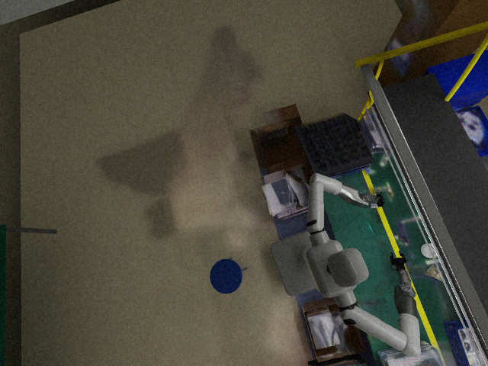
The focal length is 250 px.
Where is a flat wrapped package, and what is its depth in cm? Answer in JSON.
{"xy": [274, 192], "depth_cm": 214.2}
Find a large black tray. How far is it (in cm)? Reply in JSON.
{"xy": [338, 154], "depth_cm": 184.4}
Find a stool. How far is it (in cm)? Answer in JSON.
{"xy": [223, 280], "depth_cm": 209.6}
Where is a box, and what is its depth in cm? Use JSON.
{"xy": [284, 215], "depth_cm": 231.3}
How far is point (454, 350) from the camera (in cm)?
157.7
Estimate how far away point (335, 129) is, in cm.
189.4
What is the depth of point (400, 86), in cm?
159.1
